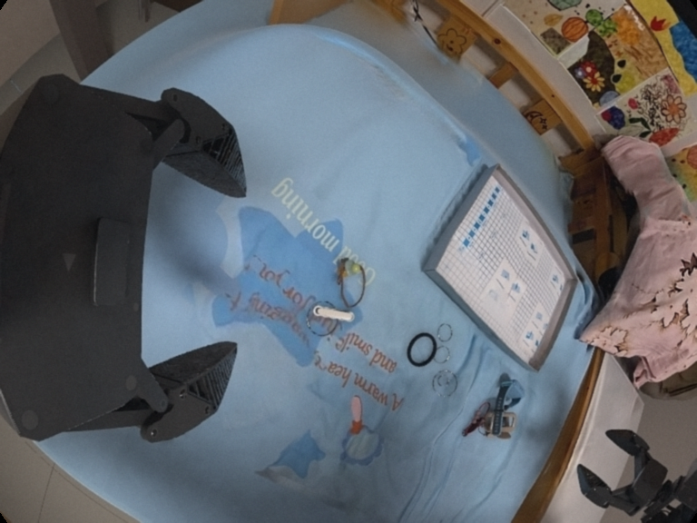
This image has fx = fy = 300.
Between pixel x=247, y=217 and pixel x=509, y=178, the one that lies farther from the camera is pixel x=509, y=178.
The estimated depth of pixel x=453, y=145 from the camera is 45 centimeters.
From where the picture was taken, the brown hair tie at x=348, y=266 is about 37 centimeters away.
